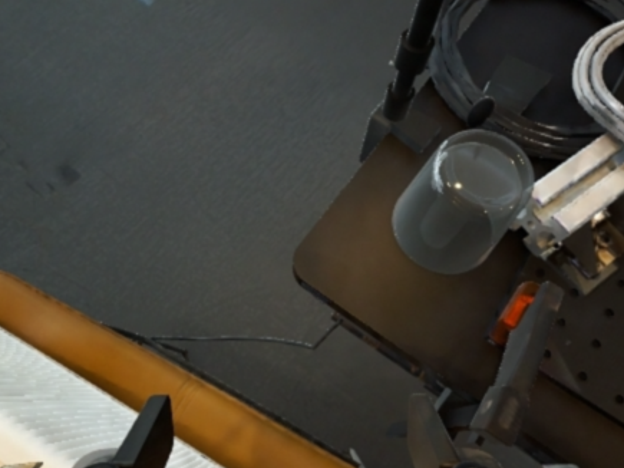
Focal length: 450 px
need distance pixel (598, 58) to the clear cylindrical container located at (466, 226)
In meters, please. 0.189 meters
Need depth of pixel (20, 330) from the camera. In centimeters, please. 38.6 centimeters
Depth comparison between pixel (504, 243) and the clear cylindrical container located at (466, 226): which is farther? pixel (504, 243)
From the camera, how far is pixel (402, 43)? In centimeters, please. 30.2 centimeters
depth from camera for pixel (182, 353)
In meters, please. 1.053 meters
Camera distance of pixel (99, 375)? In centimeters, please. 38.4 centimeters
